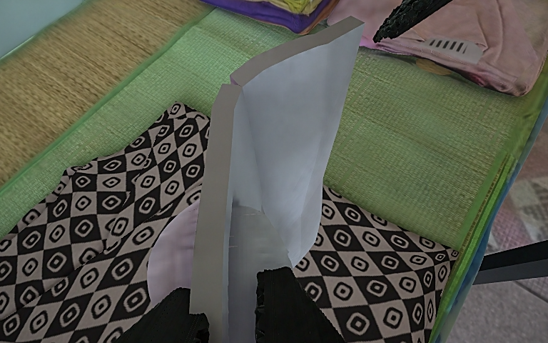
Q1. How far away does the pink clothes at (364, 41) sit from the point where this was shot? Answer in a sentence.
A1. In this image, the depth of the pink clothes at (364, 41) is roughly 55.5 cm.

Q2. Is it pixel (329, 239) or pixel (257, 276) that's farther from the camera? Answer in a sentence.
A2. Looking at pixel (329, 239) and pixel (257, 276), the one further back is pixel (329, 239).

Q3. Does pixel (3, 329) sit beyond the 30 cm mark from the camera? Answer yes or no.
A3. Yes

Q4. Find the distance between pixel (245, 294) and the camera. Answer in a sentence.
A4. In camera coordinates, pixel (245, 294) has a depth of 6.9 cm.

